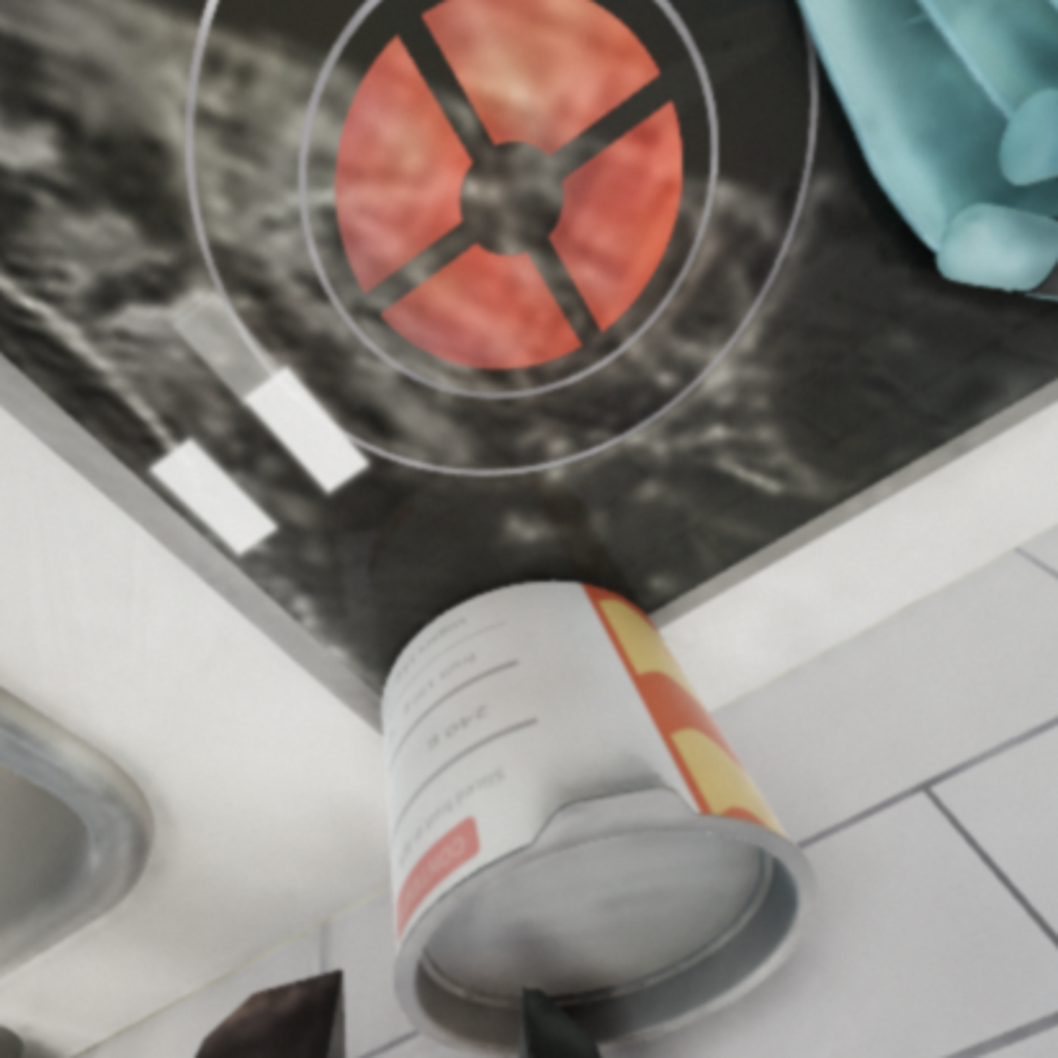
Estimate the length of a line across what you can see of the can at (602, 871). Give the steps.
Actual size ≈ 8.2 cm
Edges: (590, 584), (611, 1050)
Size in the image = √((611 - 590)² + (1050 - 584)²) = 466 px
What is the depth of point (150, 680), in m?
0.141
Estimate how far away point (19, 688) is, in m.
0.138
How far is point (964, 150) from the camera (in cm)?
10.3
